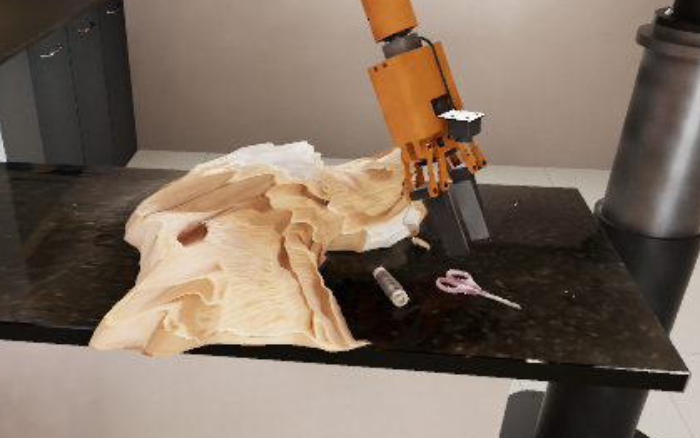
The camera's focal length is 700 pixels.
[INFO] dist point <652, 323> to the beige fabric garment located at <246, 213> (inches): 16
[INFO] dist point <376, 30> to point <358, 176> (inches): 9
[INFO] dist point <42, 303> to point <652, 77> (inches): 33
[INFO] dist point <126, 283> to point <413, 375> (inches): 15
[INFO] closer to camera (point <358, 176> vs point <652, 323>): point <652, 323>
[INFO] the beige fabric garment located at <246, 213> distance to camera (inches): 30
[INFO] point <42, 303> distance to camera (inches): 27
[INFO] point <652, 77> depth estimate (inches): 40
